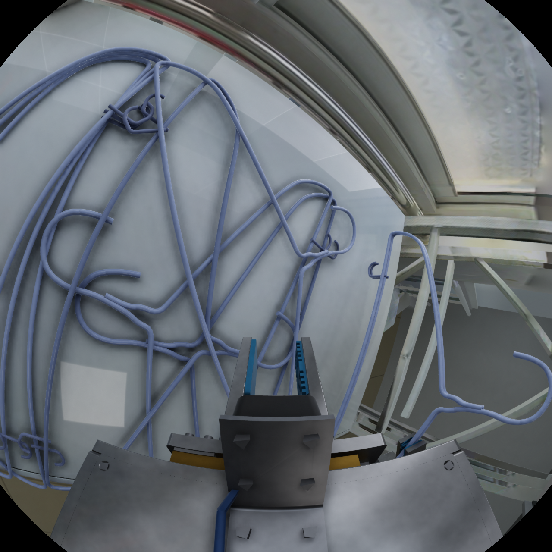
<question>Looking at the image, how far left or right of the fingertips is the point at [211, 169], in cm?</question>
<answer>6.0 cm left.</answer>
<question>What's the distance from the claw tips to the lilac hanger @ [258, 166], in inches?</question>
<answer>6.5 in.</answer>
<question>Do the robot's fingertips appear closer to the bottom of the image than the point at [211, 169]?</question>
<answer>Yes.</answer>
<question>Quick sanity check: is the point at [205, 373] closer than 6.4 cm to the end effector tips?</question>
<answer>No.</answer>
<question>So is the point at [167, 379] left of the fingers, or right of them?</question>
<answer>Left.</answer>
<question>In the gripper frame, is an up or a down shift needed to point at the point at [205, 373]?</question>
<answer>Down.</answer>
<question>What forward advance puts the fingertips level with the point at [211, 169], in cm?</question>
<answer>9.4 cm.</answer>
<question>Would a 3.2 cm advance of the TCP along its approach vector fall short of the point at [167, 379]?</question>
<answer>No.</answer>
